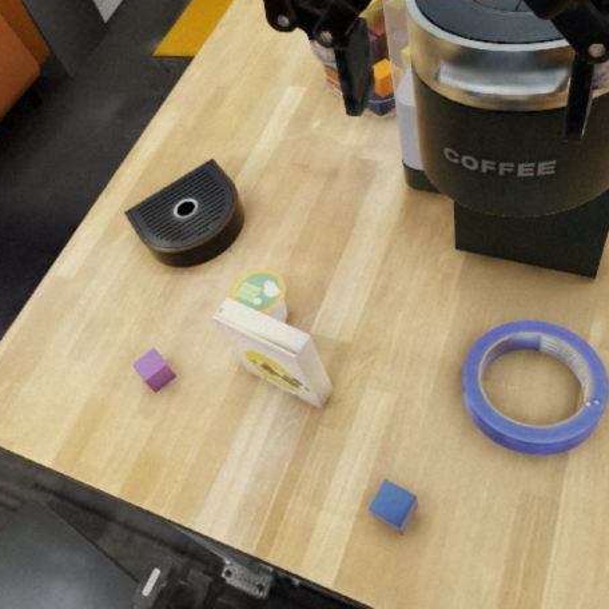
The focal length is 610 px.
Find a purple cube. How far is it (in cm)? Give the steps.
Location: (148, 370)
Endpoints: (143, 356), (165, 384)
Size in pixels = √((165 - 143)² + (384 - 356)²) = 36 px
Real size ≈ 3.4 cm
Distance from the camera = focal length × real size / size in pixels = 610 × 3.4 / 36 = 57.6 cm
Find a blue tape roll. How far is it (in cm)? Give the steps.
Location: (492, 343)
Endpoints: (536, 320), (536, 455)
Size in pixels = 455 - 320 = 135 px
Real size ≈ 10.6 cm
Distance from the camera = focal length × real size / size in pixels = 610 × 10.6 / 135 = 47.9 cm
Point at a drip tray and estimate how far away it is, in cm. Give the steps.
Location: (180, 227)
Endpoints: (147, 248), (238, 192)
Size in pixels = √((238 - 147)² + (248 - 192)²) = 107 px
Real size ≈ 11.5 cm
Distance from the camera = focal length × real size / size in pixels = 610 × 11.5 / 107 = 65.6 cm
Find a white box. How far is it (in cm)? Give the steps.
Location: (305, 375)
Endpoints: (212, 318), (329, 379)
Size in pixels = √((329 - 212)² + (379 - 318)²) = 132 px
Real size ≈ 11.2 cm
Distance from the camera = focal length × real size / size in pixels = 610 × 11.2 / 132 = 51.8 cm
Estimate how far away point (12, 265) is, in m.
1.858
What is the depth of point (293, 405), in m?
0.532
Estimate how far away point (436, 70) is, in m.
0.294
